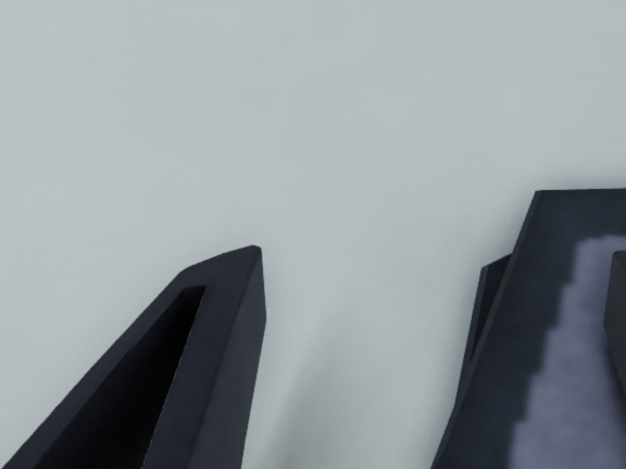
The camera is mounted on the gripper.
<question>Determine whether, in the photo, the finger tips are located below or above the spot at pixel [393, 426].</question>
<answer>above</answer>
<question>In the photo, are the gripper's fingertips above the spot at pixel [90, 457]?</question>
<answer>yes</answer>
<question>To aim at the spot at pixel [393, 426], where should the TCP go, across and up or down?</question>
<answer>left: 0.2 inches, then down: 0.9 inches</answer>
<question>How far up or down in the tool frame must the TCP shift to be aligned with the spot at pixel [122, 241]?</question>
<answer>down: 0.5 inches</answer>
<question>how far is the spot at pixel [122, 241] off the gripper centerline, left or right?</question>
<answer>left: 1.8 inches</answer>
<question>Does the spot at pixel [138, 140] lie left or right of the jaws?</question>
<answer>left</answer>
